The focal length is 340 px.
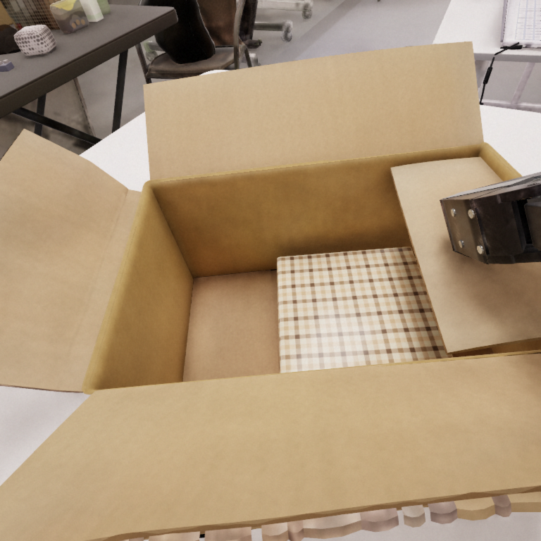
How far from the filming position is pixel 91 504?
0.081 m

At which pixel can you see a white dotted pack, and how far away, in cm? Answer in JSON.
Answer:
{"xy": [39, 41], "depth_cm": 93.7}

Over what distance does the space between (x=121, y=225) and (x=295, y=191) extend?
11.3 centimetres

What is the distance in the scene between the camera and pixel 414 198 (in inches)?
7.96

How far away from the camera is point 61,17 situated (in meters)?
1.034

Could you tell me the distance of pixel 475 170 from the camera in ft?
0.688

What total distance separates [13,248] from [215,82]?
0.516 feet

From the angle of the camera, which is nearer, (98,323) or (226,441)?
(226,441)

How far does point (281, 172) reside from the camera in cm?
22.3

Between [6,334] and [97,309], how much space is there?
0.034 meters

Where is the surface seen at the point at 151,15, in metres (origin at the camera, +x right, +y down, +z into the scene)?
(-0.385, -0.820, 1.105)

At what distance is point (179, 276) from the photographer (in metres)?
0.264

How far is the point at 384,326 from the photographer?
21.8 centimetres

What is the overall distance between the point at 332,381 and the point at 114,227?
0.145 meters

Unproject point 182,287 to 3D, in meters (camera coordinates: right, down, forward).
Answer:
(-0.068, 0.013, 0.267)

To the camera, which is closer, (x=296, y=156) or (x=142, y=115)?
(x=296, y=156)

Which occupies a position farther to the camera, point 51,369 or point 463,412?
point 51,369

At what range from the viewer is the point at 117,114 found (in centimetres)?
124.1
